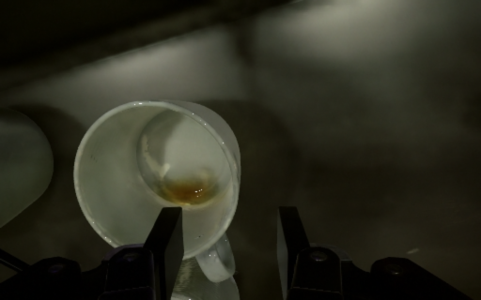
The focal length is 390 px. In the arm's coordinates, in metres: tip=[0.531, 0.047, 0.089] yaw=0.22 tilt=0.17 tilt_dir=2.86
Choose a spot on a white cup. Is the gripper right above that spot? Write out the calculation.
White cup: pixel (144, 141)
Where the gripper would land: (260, 169)
Error right in the image ≈ -0.079 m
Error up in the image ≈ 0.020 m
Image right, in the arm's axes = (cos(yaw), sin(yaw)) = (cos(0.22), sin(0.22)) = (0.976, 0.218)
Image up, in the arm's axes = (-sin(yaw), cos(yaw)) = (-0.218, 0.976)
Move = error right × image right + error up × image up = -0.079 × (0.976, 0.218) + 0.020 × (-0.218, 0.976) = (-0.081, 0.002) m
Goal = tip + move = (0.531, 0.047) + (-0.081, 0.002) = (0.450, 0.049) m
Distance to move = √((-0.081)² + 0.002²) = 0.081 m
Lined up (within 0.02 m)? 0.081 ≥ 0.02, so no
